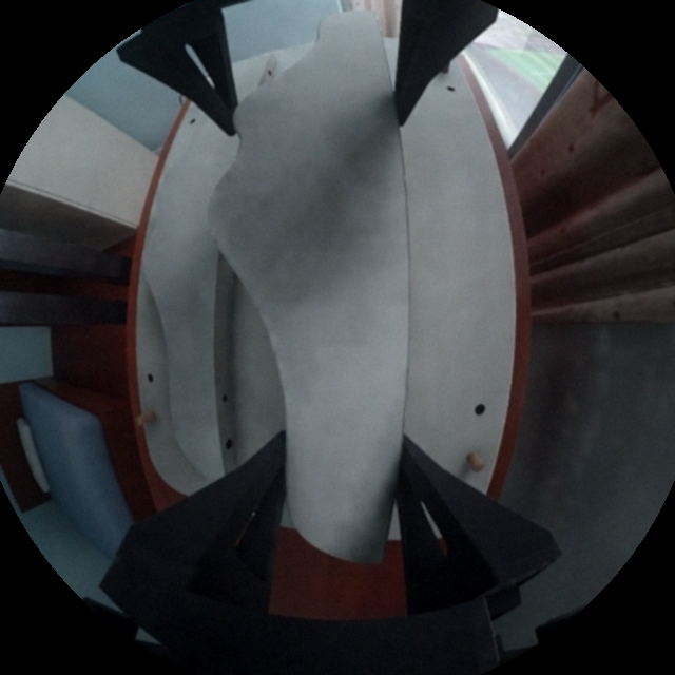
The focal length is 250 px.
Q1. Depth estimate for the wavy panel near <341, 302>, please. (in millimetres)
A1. The wavy panel near <341, 302> sits about 85 mm away.

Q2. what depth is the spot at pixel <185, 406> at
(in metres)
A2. 0.145 m from the camera.

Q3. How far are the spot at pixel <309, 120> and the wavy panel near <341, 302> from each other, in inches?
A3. It comes to 3.4 in.

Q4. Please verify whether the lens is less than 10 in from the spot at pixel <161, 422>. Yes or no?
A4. Yes.

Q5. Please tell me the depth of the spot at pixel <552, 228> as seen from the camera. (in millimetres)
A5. Somewhere near 325 mm.

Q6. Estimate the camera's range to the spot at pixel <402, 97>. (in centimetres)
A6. I'd say 7.2 cm.

